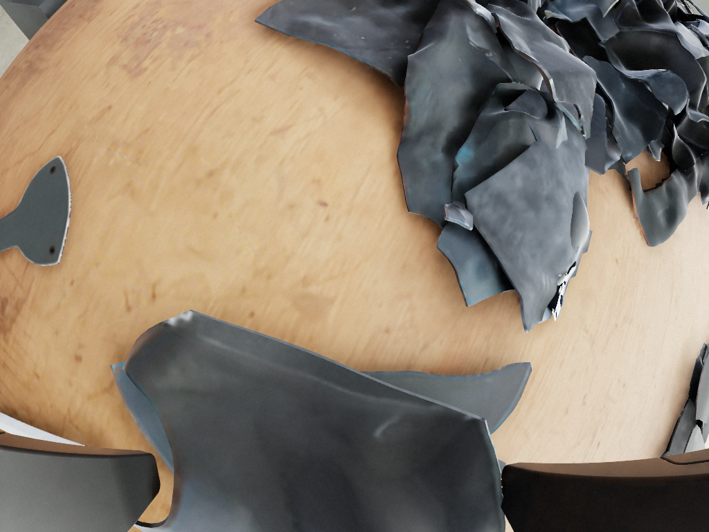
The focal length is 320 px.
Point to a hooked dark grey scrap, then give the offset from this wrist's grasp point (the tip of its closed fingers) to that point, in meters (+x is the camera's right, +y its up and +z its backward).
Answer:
(666,214), offset (0.201, 0.081, -0.077)

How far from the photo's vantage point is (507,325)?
115mm

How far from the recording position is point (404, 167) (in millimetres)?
114

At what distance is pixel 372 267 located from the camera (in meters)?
0.110

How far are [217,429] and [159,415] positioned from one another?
0.014 metres

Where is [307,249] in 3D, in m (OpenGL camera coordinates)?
(-0.016, 0.005, -0.107)

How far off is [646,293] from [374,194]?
0.542ft

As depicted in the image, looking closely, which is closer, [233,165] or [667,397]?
[233,165]

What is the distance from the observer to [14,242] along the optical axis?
0.282ft

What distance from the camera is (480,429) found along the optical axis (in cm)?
5.6

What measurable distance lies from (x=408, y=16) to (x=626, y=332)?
0.191 m

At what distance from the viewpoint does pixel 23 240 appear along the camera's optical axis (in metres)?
0.087

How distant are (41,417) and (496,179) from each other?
210 millimetres

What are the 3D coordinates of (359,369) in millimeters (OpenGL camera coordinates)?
(2, -35, -105)

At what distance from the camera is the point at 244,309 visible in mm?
102

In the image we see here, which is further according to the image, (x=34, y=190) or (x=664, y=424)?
(x=664, y=424)

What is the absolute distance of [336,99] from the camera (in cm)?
11.6
